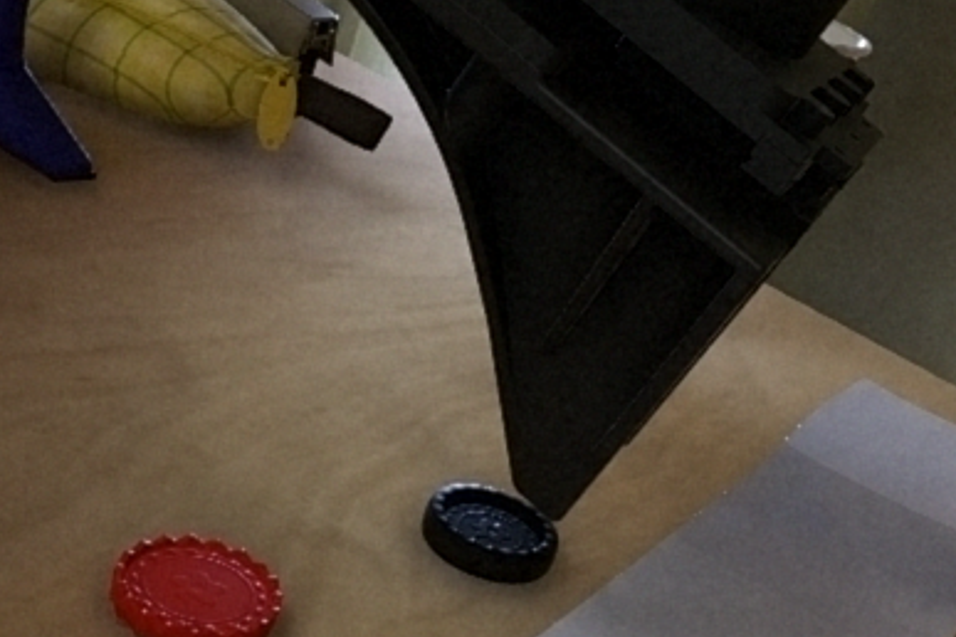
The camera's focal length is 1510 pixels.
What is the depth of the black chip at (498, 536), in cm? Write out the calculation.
Actual size ≈ 3.1 cm
Opposite edges: (424, 512), (555, 556)
Apparent size = √((555 - 424)² + (556 - 512)²) = 138 px
Depth = focal length × actual size / apparent size = 1510 × 3.1 / 138 = 33.9 cm
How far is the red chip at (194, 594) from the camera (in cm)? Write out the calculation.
Actual size ≈ 3.2 cm
Opposite edges: (113, 569), (276, 619)
Apparent size = √((276 - 113)² + (619 - 569)²) = 170 px
Depth = focal length × actual size / apparent size = 1510 × 3.2 / 170 = 28.4 cm
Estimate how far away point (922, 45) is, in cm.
220.8
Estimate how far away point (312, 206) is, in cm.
52.4
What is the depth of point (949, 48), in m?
2.19
